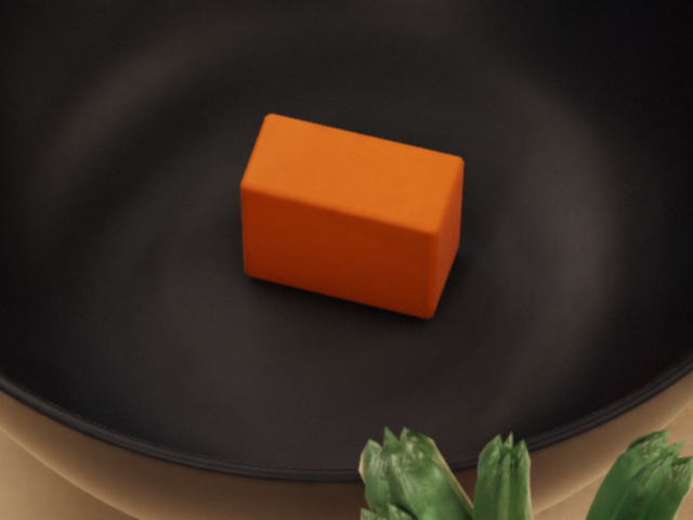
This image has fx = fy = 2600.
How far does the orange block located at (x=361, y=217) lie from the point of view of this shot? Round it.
46cm.
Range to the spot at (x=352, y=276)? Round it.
47cm.
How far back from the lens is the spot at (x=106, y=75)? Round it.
50cm.
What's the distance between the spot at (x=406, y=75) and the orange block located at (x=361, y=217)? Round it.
6cm.
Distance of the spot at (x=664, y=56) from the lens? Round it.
49cm.
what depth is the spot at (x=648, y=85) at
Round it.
49cm.
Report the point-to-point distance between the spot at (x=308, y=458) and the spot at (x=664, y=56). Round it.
10cm.
